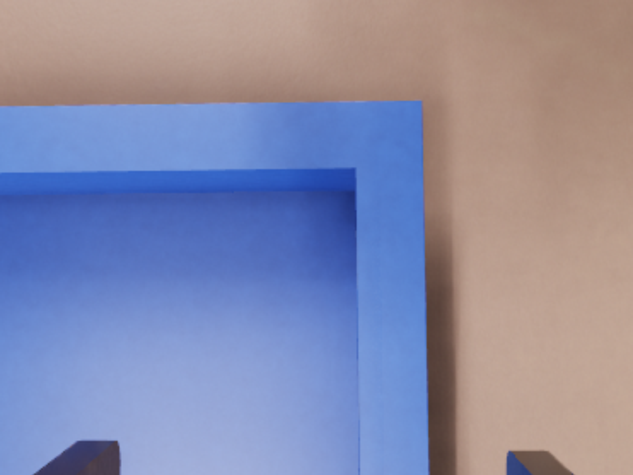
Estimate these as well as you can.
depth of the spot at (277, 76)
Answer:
342 mm
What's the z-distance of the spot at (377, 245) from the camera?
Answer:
264 mm
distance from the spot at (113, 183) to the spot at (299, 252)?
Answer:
78 mm
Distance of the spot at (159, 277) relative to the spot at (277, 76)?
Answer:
97 mm
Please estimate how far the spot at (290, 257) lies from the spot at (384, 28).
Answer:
104 mm
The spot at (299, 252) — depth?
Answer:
333 mm
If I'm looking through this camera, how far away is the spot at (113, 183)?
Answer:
303 mm
